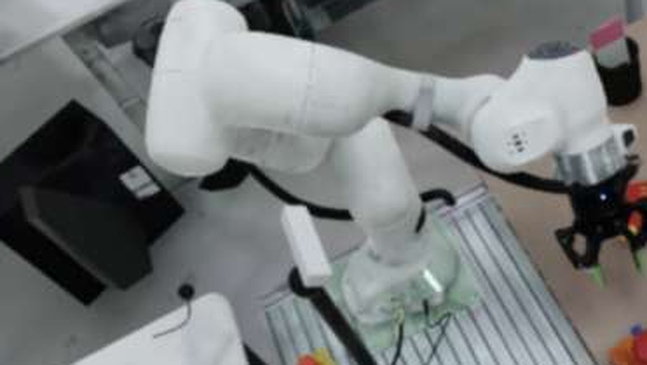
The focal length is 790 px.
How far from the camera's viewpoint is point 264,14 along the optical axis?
2.438 m

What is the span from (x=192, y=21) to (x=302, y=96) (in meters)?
0.182

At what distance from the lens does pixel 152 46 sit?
1.042 metres

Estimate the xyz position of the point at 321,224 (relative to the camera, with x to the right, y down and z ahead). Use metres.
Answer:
(-0.002, 0.140, 2.654)

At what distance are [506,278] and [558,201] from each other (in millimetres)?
192

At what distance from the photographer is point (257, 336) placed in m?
2.477

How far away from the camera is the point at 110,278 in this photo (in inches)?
90.15

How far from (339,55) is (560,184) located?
0.327 metres

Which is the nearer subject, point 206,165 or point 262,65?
point 262,65

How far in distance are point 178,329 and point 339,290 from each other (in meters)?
0.314

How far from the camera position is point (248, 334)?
8.183ft

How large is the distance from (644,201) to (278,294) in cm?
80.2

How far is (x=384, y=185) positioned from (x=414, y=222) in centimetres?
19.1

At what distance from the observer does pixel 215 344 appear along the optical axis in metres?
1.497

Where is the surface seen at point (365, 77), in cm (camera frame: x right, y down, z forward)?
(5.1, -12.2, 94.2)

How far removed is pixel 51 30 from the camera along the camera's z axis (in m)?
2.313

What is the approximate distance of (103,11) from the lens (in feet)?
7.561

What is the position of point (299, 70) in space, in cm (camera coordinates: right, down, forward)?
(-2.5, -12.5, 91.7)

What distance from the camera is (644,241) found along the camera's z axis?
1059 mm
